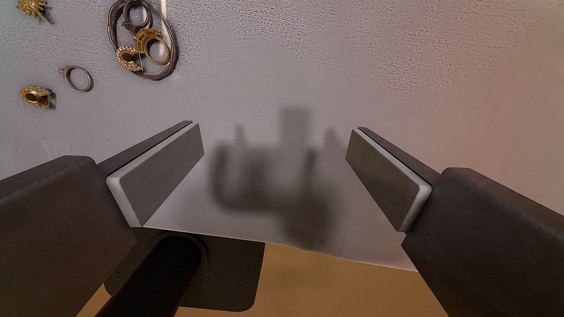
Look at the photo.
1. Give me the range from the camera to the twisted bangle @ (168,27). Give it in cm.
Approximately 13.4 cm
2. What is the distance between the camera and the small silver ring @ (64,72) (cm)?
Approximately 14.6 cm
3. So how far away from us is the small gold earring @ (31,98) in this picture (cm)?
Approximately 15.0 cm
